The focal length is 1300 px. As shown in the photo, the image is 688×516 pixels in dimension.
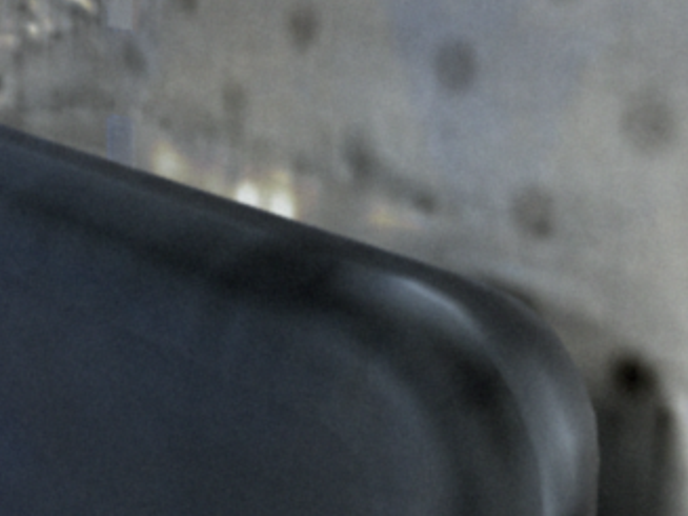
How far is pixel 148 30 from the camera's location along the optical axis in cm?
34.3

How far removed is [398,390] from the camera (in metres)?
0.185

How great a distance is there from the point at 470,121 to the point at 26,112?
0.501ft

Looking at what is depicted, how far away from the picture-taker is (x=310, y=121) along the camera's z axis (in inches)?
11.59

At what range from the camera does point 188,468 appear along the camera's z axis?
8.70 inches

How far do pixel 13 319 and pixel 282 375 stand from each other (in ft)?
0.258

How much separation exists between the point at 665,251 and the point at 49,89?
0.196 m

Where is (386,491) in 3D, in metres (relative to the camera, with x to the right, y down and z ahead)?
(0.006, 0.033, 0.187)

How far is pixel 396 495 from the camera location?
186mm

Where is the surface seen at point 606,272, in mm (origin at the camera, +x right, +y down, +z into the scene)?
(48, 3, 240)

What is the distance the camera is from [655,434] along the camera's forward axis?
23.7 centimetres

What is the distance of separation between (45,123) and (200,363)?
0.566 ft

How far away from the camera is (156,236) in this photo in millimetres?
230

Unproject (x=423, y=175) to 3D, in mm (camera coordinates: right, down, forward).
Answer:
(17, -17, 270)

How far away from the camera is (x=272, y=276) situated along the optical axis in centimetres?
21.0

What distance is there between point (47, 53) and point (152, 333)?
16.1 cm

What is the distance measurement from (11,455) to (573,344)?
0.378ft

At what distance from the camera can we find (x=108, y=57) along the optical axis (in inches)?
14.14
